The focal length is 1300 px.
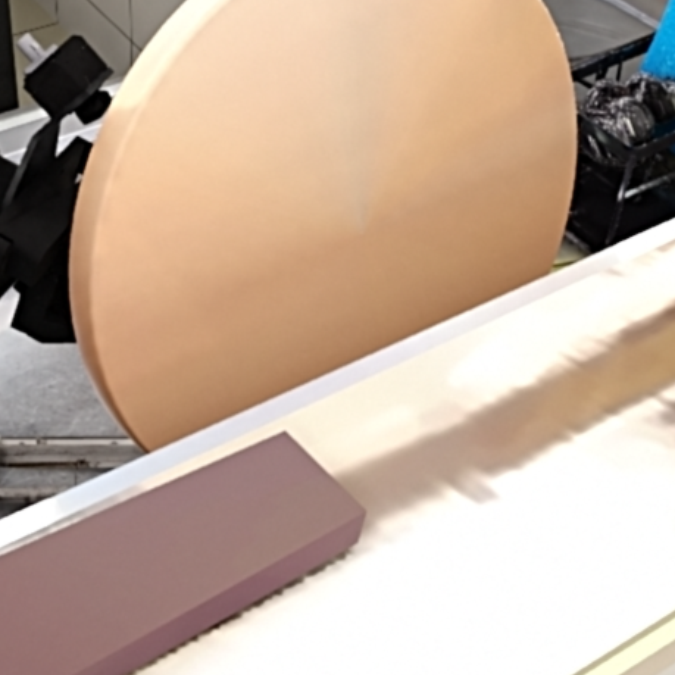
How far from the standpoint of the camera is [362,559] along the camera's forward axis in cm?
36.8

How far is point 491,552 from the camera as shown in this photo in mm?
374

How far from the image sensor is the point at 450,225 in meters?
0.524

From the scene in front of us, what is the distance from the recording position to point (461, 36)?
1.597ft

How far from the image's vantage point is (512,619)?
0.359 metres

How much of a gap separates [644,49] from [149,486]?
66.1 cm

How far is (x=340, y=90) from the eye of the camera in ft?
1.514

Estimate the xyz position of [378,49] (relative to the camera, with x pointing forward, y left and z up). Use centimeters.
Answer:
(46.5, -1.5, 10.3)

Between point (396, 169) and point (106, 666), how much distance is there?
0.776 feet

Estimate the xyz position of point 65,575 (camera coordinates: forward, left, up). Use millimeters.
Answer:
(339, 71, -62)

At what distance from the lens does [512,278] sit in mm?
560

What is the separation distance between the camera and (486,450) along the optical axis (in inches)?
15.82

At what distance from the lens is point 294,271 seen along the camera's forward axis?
0.483 meters

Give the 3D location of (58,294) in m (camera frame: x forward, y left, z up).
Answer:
(0.593, 0.129, 0.020)

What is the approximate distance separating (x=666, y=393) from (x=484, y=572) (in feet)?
0.324

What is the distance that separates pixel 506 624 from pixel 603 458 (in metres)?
0.071
